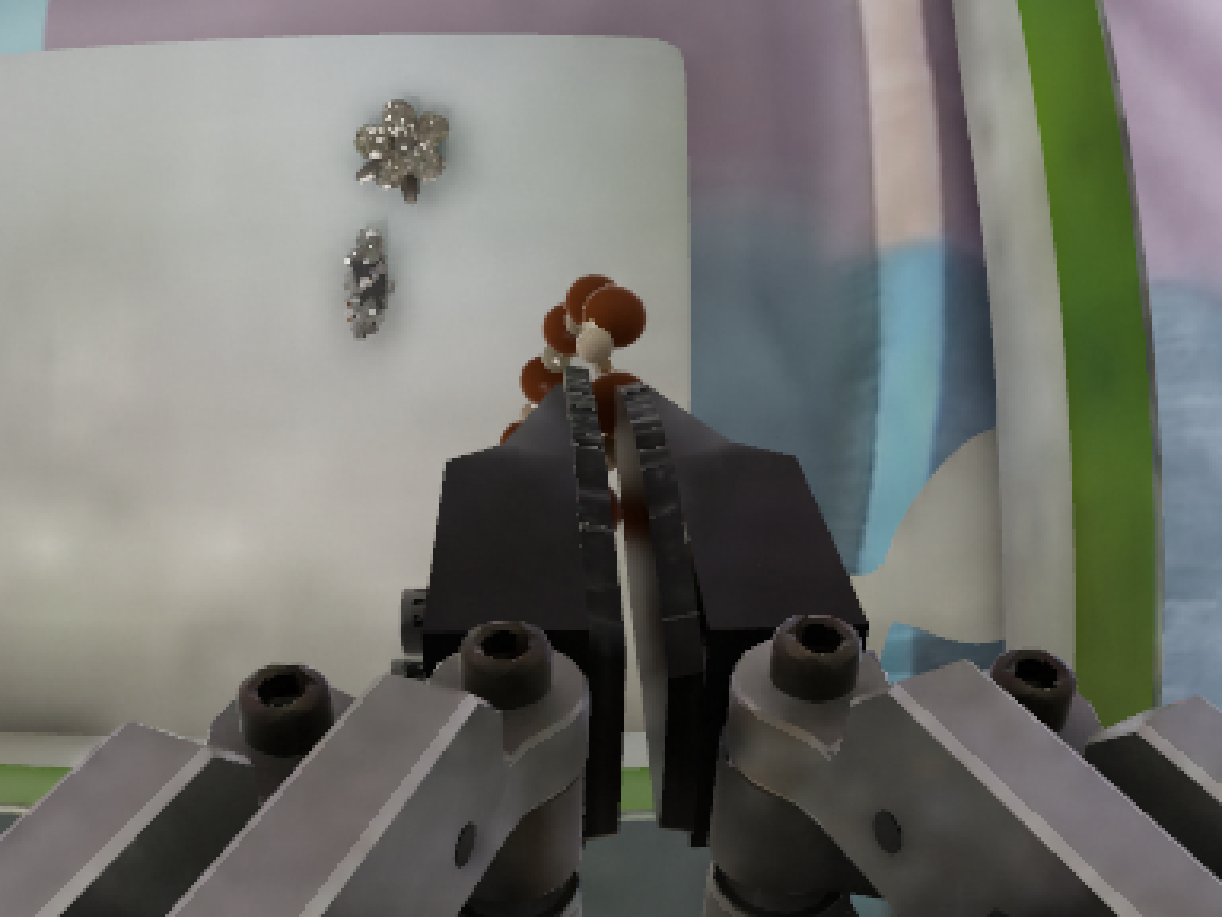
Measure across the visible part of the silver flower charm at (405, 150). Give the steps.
Real span ≈ 2.1 cm
Edges: (359, 130), (444, 167)
Span in the image = √((444 - 359)² + (167 - 130)²) = 93 px
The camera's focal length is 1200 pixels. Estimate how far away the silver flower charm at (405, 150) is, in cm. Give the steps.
Distance = focal length × real span / span in the image = 1200 × 2.1 / 93 = 27.1 cm
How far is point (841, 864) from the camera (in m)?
0.072
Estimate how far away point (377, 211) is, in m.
0.269
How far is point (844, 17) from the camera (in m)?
0.257
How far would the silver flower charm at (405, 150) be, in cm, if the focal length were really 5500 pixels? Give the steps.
Distance = focal length × real span / span in the image = 5500 × 2.1 / 93 = 124.2 cm
